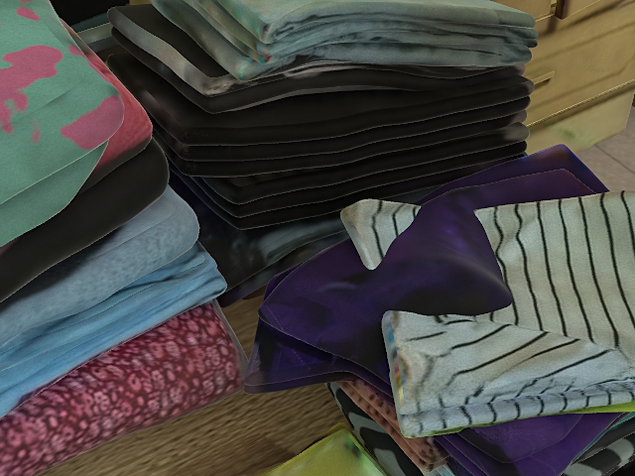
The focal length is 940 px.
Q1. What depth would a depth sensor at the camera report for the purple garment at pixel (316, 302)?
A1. 0.791 m

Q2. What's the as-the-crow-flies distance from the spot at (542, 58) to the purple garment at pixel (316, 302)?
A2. 0.946 m

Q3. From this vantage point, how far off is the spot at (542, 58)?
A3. 1.581 m

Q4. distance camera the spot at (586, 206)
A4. 0.875 m

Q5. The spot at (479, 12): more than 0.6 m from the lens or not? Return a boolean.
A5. True

